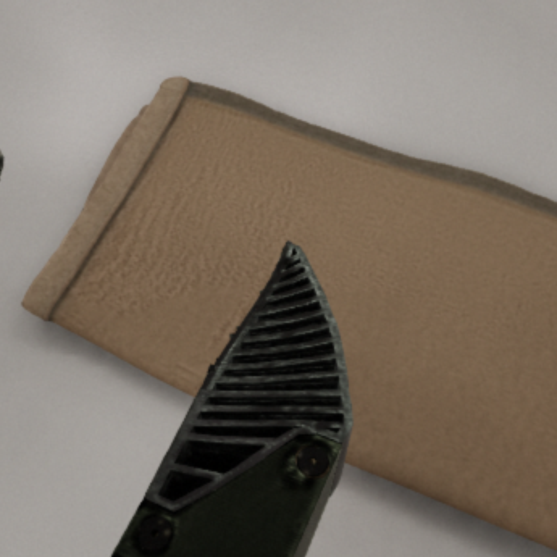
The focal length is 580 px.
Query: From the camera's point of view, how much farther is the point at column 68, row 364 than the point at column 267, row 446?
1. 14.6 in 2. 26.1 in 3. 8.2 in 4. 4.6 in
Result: 3. 8.2 in
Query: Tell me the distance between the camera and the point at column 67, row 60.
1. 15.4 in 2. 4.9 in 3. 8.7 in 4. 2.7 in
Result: 1. 15.4 in
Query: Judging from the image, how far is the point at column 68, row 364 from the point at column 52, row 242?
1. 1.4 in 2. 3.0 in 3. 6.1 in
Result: 2. 3.0 in
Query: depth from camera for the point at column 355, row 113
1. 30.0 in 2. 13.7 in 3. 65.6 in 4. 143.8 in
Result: 2. 13.7 in
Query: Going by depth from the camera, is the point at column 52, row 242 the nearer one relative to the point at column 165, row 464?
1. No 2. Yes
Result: 1. No
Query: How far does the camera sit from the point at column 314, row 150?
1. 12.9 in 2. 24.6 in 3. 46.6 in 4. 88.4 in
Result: 1. 12.9 in
